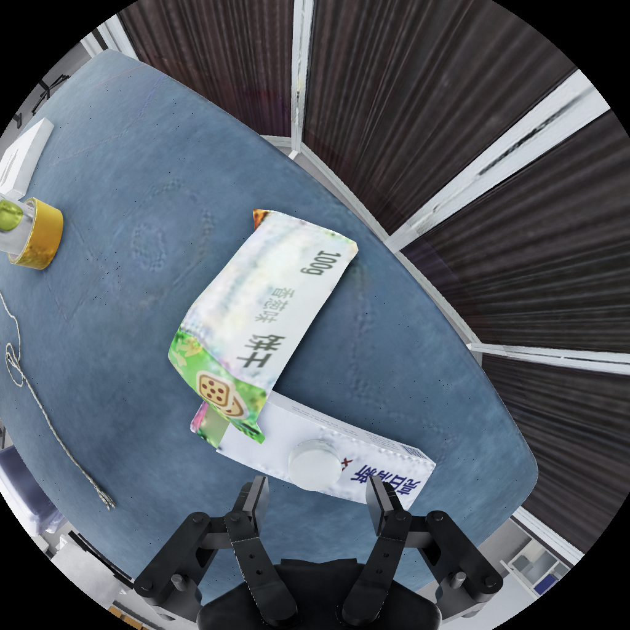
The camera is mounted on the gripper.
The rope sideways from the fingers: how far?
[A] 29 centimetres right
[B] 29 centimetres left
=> B
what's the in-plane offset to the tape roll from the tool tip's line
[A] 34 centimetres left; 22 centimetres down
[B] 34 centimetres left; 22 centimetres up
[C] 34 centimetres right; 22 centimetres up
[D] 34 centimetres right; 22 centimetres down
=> B
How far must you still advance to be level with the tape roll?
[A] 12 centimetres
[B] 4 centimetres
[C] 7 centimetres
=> B
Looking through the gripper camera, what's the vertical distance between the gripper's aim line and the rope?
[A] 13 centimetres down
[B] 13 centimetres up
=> A
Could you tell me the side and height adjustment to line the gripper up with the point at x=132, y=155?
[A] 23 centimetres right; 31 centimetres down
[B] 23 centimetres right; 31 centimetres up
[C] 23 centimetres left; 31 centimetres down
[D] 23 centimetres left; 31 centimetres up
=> D
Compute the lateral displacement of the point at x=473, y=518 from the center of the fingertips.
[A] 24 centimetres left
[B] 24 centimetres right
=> B
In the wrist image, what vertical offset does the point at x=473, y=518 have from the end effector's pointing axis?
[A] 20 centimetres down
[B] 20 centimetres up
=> A
